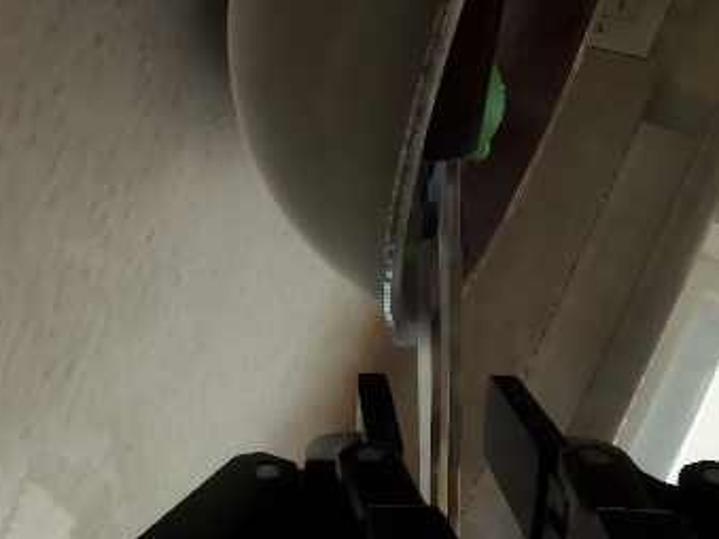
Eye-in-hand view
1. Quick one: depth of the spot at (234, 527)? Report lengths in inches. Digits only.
4.1
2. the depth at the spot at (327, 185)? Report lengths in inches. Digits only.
5.8
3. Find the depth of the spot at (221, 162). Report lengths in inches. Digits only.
8.5
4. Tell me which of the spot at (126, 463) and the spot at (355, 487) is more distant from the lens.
spot at (126, 463)
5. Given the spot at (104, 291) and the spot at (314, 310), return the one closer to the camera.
spot at (104, 291)
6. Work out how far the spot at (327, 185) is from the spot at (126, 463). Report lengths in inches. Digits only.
5.8
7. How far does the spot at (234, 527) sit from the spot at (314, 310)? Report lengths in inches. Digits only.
10.2
